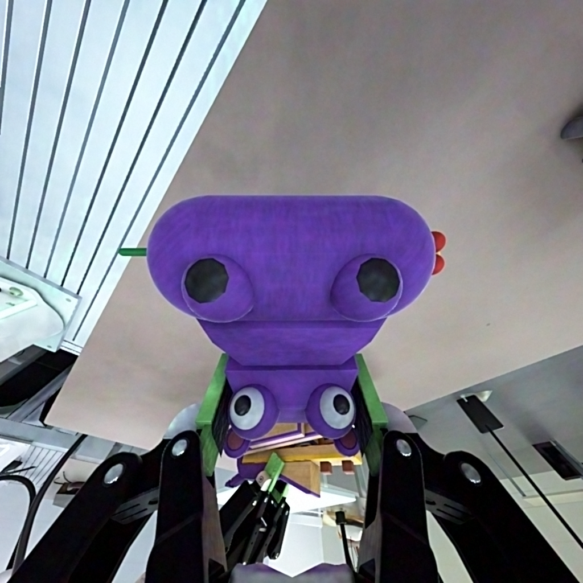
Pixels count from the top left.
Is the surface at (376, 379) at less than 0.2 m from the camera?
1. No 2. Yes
1
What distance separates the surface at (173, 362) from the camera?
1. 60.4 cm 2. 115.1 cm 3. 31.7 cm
3
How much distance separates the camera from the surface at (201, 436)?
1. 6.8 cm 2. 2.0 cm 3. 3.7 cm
1
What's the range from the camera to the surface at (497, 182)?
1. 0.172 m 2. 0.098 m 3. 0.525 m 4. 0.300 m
1
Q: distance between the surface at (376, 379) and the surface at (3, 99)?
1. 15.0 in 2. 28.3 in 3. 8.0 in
2
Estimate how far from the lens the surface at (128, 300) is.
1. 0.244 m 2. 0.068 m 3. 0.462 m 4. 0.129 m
1
